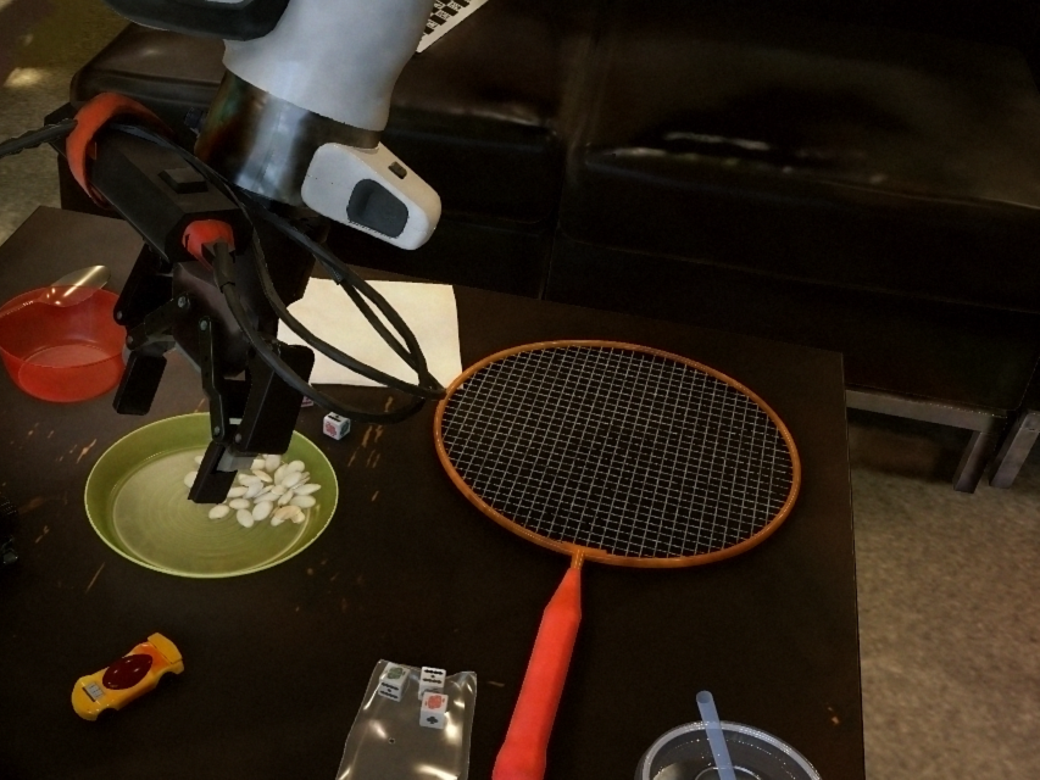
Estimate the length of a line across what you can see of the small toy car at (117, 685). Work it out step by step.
Actual span ~ 7.4 cm
Opposite edges: (75, 711), (177, 649)
Span in the image = sqrt((177 - 75)**2 + (711 - 649)**2) = 119 px
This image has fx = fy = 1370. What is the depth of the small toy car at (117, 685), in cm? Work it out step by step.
Distance = focal length * actual span / span in the image = 1370 * 7.4 / 119 = 85.2 cm
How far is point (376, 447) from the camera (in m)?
1.101
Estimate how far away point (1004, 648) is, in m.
1.525
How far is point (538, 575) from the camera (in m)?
0.994
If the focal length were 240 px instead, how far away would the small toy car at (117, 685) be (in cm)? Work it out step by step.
Distance = focal length * actual span / span in the image = 240 * 7.4 / 119 = 14.9 cm
